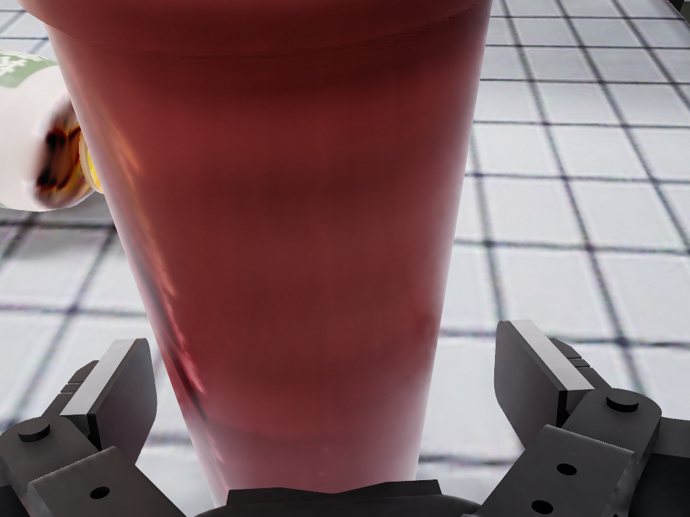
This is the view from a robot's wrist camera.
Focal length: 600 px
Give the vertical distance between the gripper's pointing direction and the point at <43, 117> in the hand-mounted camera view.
up by 54 mm

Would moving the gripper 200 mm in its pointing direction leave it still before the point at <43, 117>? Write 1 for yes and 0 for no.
0

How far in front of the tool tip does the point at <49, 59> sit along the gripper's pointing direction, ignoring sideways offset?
111 mm

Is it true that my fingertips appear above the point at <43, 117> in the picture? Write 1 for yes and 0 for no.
0

